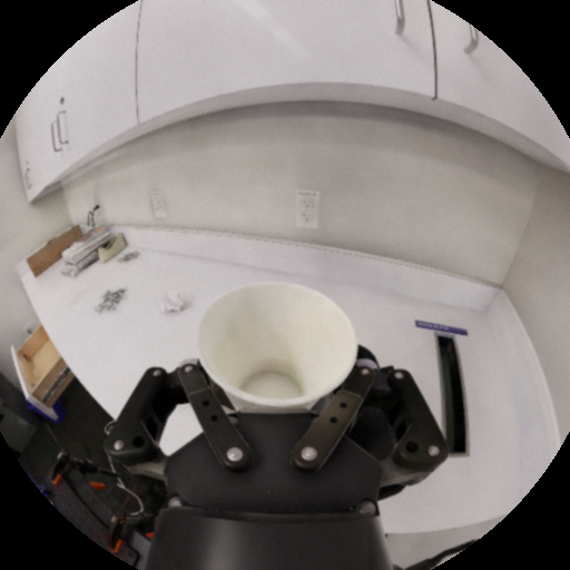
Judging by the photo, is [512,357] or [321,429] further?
[512,357]

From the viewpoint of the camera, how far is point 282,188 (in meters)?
0.565

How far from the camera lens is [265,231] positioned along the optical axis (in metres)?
0.662

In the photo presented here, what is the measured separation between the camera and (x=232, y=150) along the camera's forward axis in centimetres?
53.8

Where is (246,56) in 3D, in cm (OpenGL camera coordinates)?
(-4.5, 26.6, -15.4)

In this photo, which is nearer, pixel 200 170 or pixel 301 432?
pixel 301 432

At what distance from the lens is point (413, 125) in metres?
0.351

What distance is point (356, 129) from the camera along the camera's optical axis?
409 millimetres

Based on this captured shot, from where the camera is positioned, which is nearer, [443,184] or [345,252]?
[443,184]

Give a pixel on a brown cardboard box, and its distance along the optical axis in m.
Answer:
(41, 259), 0.759 m

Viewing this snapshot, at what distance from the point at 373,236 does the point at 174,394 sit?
1.895ft

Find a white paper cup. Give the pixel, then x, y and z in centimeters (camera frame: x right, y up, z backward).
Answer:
(293,343), at (0.7, -4.7, -17.4)

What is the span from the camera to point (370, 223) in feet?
1.763

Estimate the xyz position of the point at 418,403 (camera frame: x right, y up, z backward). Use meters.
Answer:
(0.061, -0.054, -0.078)

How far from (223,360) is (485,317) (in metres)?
0.765

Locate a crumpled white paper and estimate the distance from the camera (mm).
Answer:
(169, 300), 533 mm

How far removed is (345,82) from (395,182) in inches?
14.42

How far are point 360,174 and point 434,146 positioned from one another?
0.680 ft

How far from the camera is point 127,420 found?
6.6 centimetres

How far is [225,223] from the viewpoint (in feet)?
2.277
